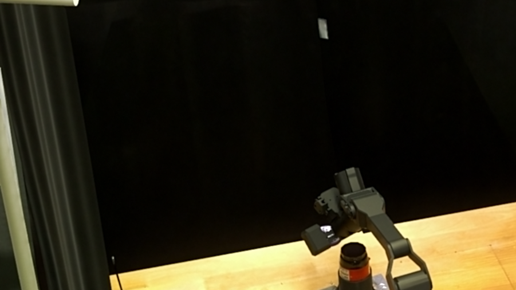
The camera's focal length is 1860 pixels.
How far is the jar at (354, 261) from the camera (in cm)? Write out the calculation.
Physical span ≈ 9.1 cm
Edge pixels: (354, 241), (354, 280)
Span in the image = 280 - 241 = 39 px
Depth = focal length · physical span / span in the image = 1860 · 9.1 / 39 = 434.0 cm
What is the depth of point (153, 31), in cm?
440.1
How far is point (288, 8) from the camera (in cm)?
438.1
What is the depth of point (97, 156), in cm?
460.4
